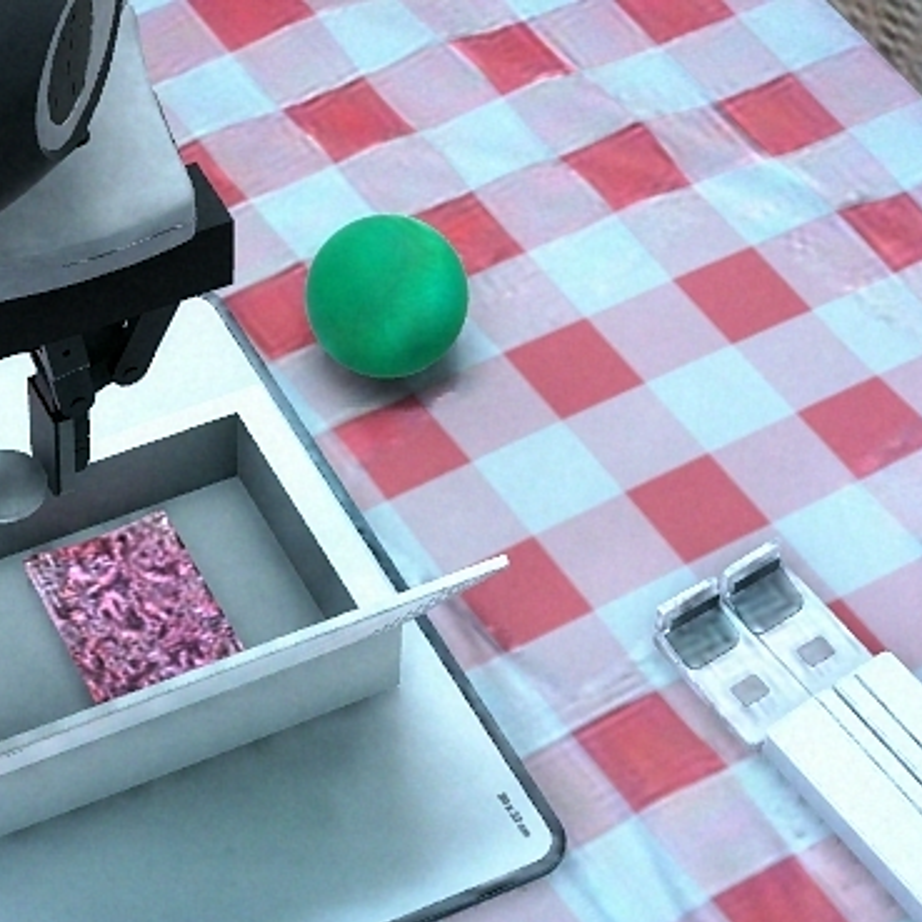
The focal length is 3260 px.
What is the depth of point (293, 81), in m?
1.37
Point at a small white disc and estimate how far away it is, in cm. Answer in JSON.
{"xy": [16, 478], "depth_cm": 104.2}
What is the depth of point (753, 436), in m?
1.25
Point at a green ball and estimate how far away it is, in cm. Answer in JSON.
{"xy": [401, 271], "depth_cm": 122.0}
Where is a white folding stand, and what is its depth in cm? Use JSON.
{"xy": [813, 720], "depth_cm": 114.5}
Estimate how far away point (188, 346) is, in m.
1.27
